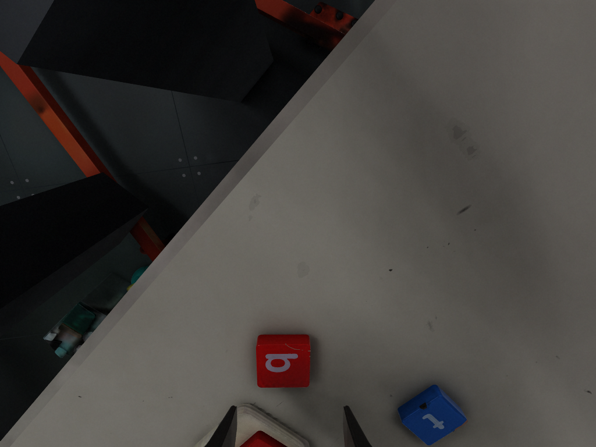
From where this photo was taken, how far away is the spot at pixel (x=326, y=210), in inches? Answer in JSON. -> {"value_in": 6.6}
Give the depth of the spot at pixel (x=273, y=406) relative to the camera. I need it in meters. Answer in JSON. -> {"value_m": 0.212}
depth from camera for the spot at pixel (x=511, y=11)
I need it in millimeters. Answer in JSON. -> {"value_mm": 141}
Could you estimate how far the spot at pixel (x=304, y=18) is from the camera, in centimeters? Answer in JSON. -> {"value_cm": 73.2}
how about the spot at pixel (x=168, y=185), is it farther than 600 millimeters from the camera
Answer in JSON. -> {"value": true}
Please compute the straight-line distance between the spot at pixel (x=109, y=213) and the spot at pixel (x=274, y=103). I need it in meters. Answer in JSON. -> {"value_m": 0.501}
